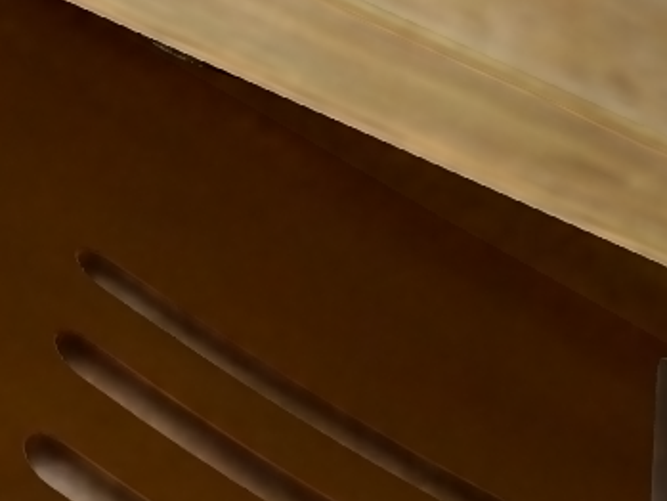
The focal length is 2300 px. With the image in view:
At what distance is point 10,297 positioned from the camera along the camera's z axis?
1.499 feet

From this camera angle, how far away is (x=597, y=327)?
61.3 centimetres

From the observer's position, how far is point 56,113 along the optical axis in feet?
1.815

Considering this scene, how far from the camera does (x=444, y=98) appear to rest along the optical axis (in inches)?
10.31

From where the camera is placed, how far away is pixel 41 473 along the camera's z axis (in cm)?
43.4

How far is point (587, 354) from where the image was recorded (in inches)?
23.90

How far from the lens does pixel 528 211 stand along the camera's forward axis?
2.021 ft

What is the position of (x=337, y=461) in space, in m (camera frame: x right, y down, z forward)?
(0.001, 0.045, 0.495)

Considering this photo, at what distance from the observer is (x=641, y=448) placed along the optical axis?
23.34 inches

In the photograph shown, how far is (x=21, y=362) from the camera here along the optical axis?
0.441m

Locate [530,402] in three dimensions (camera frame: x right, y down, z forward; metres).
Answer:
(0.049, 0.038, 0.579)
